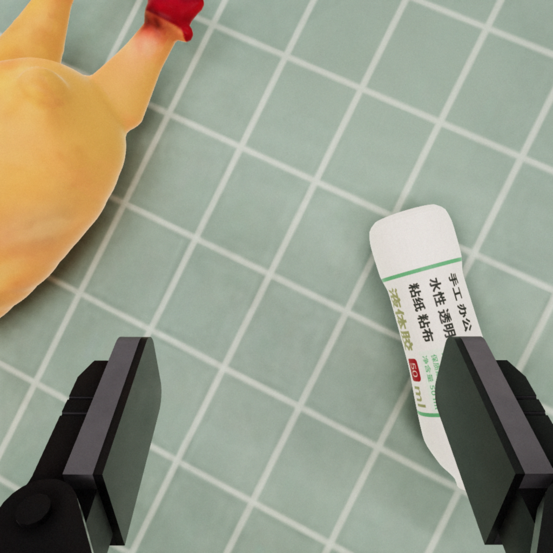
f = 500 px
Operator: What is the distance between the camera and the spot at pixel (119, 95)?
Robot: 0.200 m
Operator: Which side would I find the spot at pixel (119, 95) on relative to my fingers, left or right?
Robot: left
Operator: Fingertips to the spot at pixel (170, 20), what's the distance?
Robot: 0.152 m
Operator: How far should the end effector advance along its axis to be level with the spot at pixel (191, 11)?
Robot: 0.137 m
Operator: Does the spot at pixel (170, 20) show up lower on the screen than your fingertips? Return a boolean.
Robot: false
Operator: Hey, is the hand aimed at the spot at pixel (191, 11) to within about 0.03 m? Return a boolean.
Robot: false
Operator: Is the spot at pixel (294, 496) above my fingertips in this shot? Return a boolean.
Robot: false
